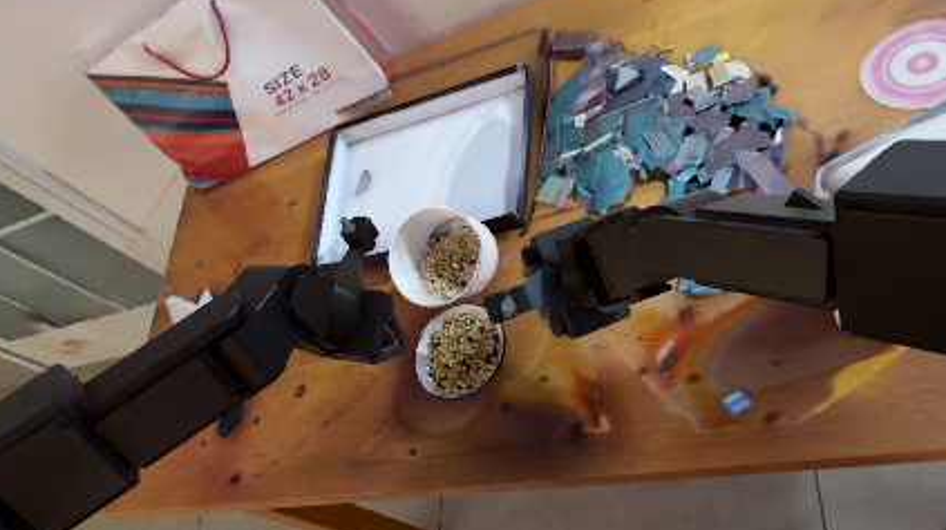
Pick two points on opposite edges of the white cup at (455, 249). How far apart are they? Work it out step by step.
Actual size ≈ 13.0 cm
Edge pixels: (389, 271), (493, 237)
Size in the image = √((493 − 389)² + (271 − 237)²) = 109 px
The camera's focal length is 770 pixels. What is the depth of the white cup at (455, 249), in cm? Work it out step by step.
Distance from the camera = focal length × actual size / size in the image = 770 × 13.0 / 109 = 91.8 cm
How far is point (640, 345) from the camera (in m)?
0.80
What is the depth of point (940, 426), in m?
0.63
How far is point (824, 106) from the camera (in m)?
0.80
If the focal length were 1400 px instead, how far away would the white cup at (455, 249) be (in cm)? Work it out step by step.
Distance from the camera = focal length × actual size / size in the image = 1400 × 13.0 / 109 = 167.0 cm
